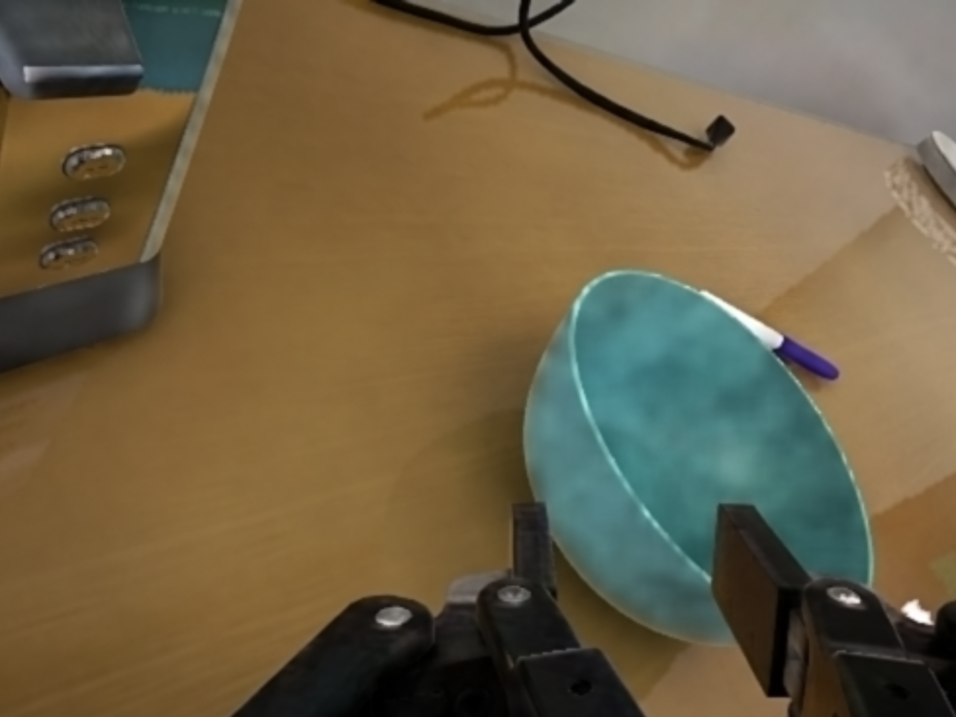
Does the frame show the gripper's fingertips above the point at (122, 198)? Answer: no
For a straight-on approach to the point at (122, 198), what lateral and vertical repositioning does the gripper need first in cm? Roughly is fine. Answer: left 13 centimetres and up 7 centimetres
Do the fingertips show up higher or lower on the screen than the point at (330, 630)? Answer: higher
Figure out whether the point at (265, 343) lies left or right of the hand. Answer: left
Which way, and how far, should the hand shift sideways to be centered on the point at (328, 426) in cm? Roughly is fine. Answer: left 9 centimetres
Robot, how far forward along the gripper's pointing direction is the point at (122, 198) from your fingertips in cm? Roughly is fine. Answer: 8 centimetres
